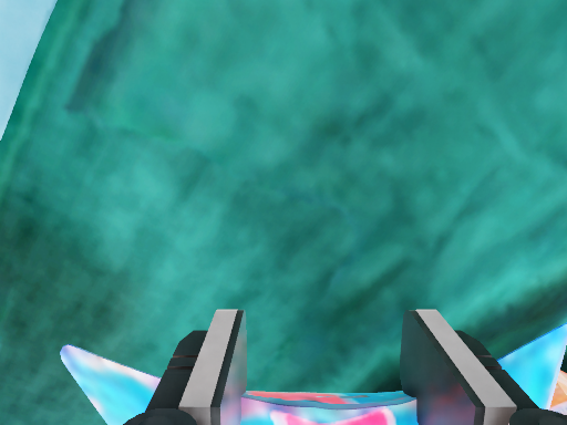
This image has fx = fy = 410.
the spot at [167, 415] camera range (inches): 2.4
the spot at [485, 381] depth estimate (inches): 2.8
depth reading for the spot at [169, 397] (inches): 2.9
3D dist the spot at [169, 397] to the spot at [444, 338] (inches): 2.2
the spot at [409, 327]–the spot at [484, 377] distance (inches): 1.0
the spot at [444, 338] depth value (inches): 3.4
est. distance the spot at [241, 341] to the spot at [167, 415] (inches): 1.3
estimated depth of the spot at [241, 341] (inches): 3.7
